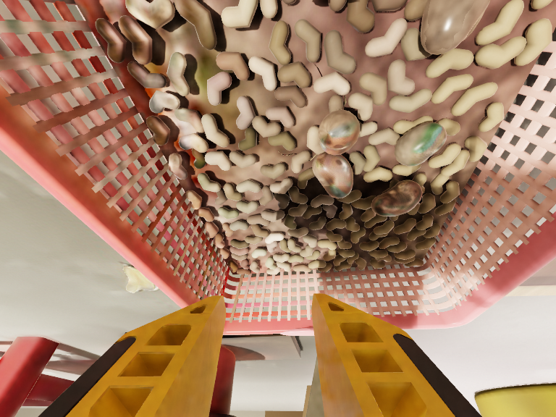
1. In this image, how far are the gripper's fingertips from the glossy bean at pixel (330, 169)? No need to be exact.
0.08 meters
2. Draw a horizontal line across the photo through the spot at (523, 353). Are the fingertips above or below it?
above
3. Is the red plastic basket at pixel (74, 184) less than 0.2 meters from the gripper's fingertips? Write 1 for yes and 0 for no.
1
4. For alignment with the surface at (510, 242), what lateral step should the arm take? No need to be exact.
0.15 meters to the right
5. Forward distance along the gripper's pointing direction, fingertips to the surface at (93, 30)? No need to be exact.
0.07 meters
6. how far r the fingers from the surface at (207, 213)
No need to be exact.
0.10 meters
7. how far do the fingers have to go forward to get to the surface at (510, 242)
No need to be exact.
0.05 meters
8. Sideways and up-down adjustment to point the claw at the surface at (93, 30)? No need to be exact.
0.08 meters to the left, 0.11 meters up
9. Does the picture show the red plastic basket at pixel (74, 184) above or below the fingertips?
above
